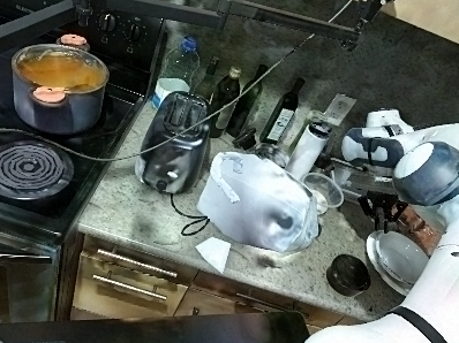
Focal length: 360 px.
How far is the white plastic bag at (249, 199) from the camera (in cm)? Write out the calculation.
Physical size ≈ 30.9 cm
Edges: (206, 183), (318, 225)
Apparent size = √((318 - 206)² + (225 - 183)²) = 120 px
Depth = focal length · physical size / apparent size = 360 · 30.9 / 120 = 92.7 cm
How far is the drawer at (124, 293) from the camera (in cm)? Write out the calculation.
Physical size ≈ 29.8 cm
Edges: (76, 278), (175, 310)
Apparent size = √((175 - 76)² + (310 - 278)²) = 104 px
Depth = focal length · physical size / apparent size = 360 · 29.8 / 104 = 103.2 cm
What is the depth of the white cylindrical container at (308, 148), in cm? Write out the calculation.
Physical size ≈ 7.4 cm
Edges: (297, 142), (319, 154)
Apparent size = √((319 - 297)² + (154 - 142)²) = 25 px
Depth = focal length · physical size / apparent size = 360 · 7.4 / 25 = 106.6 cm
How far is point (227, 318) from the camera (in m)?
0.783
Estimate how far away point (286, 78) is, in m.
1.198
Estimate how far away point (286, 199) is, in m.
0.857
